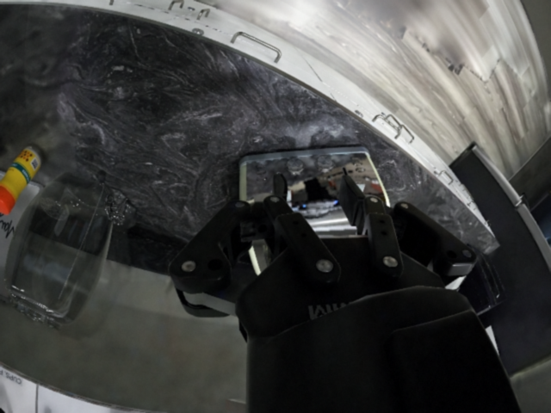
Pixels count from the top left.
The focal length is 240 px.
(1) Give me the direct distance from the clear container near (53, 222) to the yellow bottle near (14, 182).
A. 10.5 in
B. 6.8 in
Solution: B
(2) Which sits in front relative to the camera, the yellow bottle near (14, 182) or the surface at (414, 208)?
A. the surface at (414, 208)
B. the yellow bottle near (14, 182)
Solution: A
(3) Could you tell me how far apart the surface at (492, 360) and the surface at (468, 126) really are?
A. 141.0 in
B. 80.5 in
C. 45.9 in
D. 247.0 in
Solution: B
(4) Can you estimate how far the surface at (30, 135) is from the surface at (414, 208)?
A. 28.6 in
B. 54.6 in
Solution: A
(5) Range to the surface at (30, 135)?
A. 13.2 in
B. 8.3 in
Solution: A
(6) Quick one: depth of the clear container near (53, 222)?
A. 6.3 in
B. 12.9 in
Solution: B
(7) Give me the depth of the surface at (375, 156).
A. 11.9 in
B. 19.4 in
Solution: B
